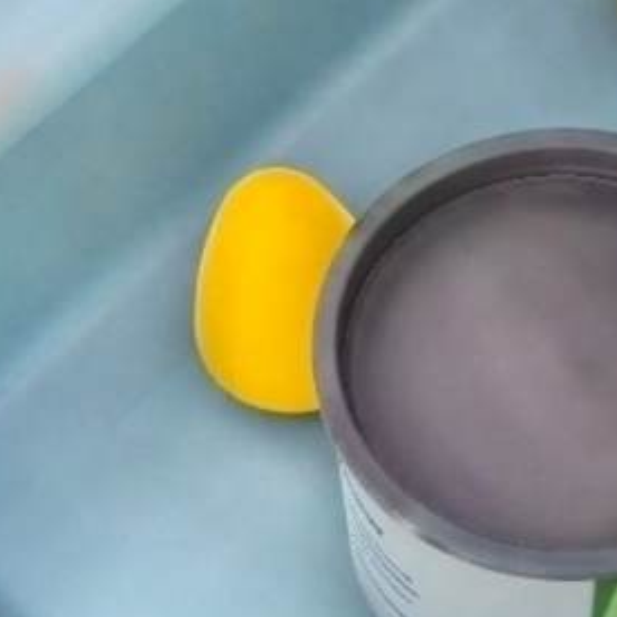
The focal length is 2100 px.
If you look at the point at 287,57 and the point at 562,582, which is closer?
the point at 562,582

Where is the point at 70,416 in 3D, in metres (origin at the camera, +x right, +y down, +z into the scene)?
(-0.038, 0.017, 0.334)

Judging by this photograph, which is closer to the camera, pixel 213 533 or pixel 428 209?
pixel 428 209

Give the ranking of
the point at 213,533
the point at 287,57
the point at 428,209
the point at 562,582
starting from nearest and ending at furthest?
the point at 562,582 < the point at 428,209 < the point at 213,533 < the point at 287,57

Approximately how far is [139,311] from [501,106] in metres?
0.071

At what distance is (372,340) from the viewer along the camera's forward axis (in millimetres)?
279

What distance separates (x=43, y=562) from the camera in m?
0.322

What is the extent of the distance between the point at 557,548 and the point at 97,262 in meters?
0.113

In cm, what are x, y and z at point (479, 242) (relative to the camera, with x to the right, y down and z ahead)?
(2.3, -0.9, 28.5)

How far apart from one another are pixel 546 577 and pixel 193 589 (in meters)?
0.080

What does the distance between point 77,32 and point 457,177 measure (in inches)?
2.43

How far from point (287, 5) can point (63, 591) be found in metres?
0.099

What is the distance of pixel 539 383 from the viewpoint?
0.274 m

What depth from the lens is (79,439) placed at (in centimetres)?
33.2

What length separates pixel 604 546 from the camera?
0.254 meters

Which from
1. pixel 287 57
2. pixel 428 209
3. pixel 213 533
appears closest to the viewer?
pixel 428 209

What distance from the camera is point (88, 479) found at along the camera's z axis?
32.9 centimetres

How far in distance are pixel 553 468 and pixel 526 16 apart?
122 mm

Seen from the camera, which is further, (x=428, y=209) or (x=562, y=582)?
(x=428, y=209)

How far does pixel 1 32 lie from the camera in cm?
30.5

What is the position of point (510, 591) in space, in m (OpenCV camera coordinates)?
(0.026, 0.036, 0.264)

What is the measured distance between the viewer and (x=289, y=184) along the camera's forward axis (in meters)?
0.307

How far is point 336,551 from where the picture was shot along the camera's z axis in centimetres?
32.0
